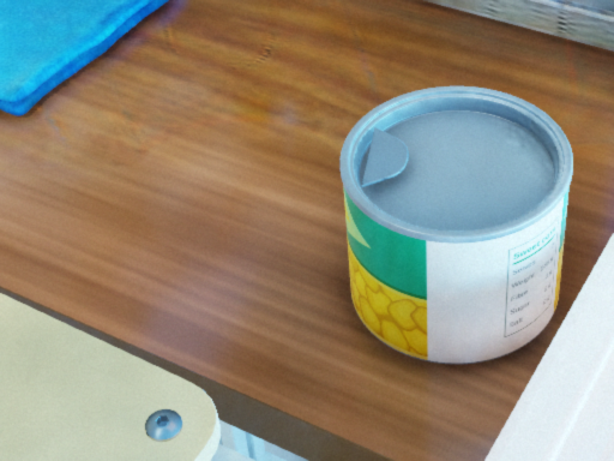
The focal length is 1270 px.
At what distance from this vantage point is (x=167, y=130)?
465 mm

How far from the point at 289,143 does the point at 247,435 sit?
0.673 meters

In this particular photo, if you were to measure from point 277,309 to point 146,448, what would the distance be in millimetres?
107

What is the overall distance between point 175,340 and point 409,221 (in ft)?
0.284

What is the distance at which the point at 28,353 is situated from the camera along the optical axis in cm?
32.0

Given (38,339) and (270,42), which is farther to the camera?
(270,42)

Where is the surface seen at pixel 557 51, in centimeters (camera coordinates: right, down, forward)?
(9.5, -6.8, 48.2)

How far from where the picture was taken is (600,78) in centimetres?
46.8

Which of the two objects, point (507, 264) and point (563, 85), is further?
point (563, 85)

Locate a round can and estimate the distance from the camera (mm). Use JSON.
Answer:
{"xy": [518, 293], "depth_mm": 359}

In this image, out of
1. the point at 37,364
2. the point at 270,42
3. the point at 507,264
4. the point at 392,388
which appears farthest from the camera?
the point at 270,42

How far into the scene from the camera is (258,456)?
3.631ft

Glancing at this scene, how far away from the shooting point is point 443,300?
1.168 feet

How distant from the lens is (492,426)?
35.9 cm

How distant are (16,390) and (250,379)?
0.279 ft

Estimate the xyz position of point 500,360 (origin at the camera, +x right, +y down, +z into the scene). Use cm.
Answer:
(5.7, 3.8, 37.6)

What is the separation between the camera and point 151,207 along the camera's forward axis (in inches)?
17.14

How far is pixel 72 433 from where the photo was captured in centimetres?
30.1
